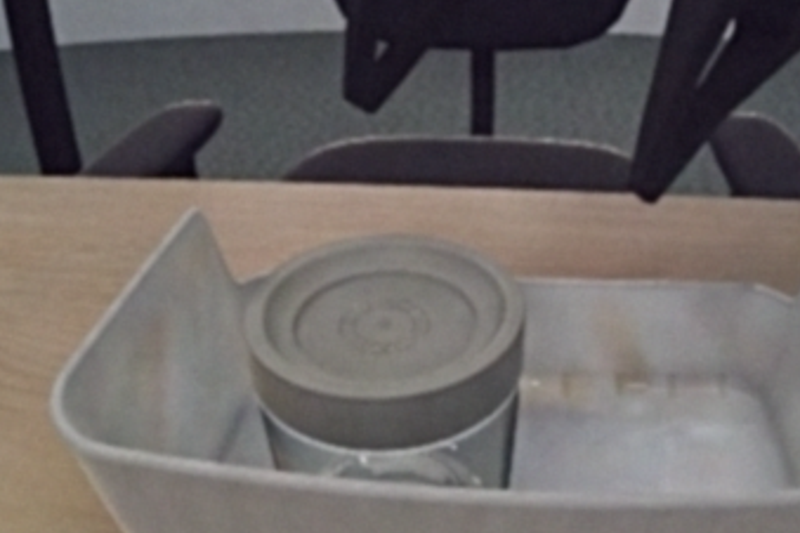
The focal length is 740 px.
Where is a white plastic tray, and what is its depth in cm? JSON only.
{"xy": [626, 463], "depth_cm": 25.2}
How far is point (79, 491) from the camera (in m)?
0.251
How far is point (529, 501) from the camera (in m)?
0.138
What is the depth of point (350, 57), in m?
0.229
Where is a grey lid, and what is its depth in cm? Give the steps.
Pixel: (435, 321)
Opposite edges: (246, 343), (523, 343)
Size in the image = 523 − 246 = 277 px
Real size ≈ 7.3 cm
Depth = focal length × real size / size in the image = 740 × 7.3 / 277 = 19.5 cm
